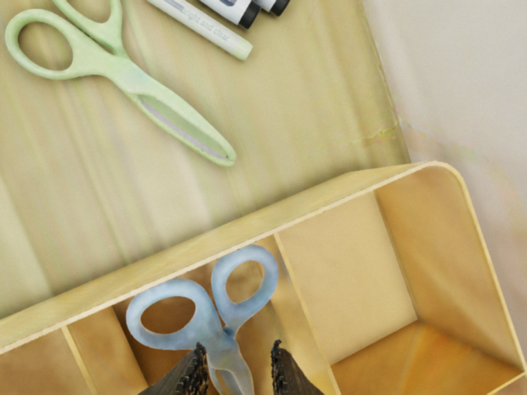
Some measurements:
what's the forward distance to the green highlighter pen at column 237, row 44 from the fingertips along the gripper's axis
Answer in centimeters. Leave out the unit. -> 11
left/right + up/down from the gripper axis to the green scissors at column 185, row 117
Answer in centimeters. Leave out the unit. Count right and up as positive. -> -3, 8
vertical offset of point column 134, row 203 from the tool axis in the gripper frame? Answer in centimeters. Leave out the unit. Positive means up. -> 3
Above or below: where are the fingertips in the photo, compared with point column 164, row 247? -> Below.
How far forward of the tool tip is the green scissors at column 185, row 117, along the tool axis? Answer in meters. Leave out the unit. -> 0.09
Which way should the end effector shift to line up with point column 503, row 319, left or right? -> right
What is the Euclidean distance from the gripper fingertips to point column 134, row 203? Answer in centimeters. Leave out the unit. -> 11
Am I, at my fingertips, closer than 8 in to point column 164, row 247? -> Yes.
